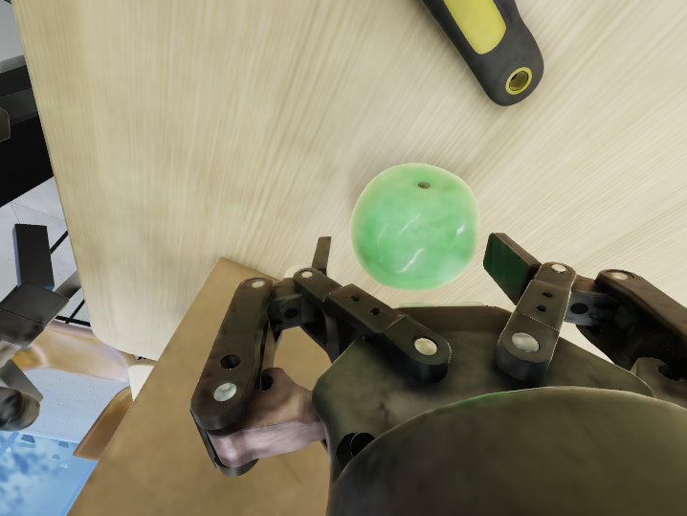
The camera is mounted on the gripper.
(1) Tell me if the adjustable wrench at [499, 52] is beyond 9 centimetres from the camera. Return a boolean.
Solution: True
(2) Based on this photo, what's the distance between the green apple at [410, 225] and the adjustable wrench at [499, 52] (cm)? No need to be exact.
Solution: It comes to 9 centimetres.
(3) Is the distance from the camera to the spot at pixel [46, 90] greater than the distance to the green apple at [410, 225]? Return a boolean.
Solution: True
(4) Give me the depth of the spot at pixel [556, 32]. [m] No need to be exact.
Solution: It's 0.14 metres away.
